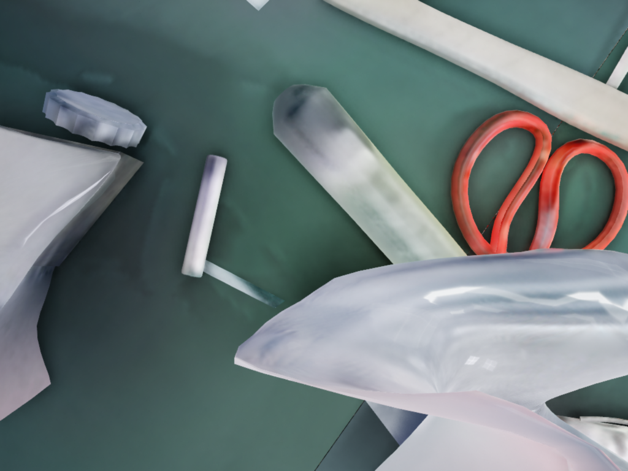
**Question:** What's the 3D distance the flat white bar near (464, 46) to the scalloped disc near (82, 121)? Give it in cm. Return JSON.
**Answer:** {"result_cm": 24.3}

**Question:** Please compute the straight-line distance between the red scissors near (548, 191) and the small whitish tube near (211, 173). Give it in cm. Return JSON.
**Answer:** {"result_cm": 21.8}

**Question:** camera to the scalloped disc near (82, 121) distance pls
Give it in cm. Return JSON.
**Answer:** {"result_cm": 50.2}

**Question:** Depth estimate for the flat white bar near (464, 46), please. Give it in cm. Return JSON.
**Answer:** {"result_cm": 53.2}

**Question:** What is the depth separation between point (419, 402) and the red scissors near (548, 191), the farther of the two? Give it in cm. Return JSON.
**Answer:** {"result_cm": 21.3}

**Question:** Not the pixel distance, the real one: how far is point (419, 402) from the translucent bottle near (368, 186)? Give it in cm. Return JSON.
**Answer:** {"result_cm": 21.2}

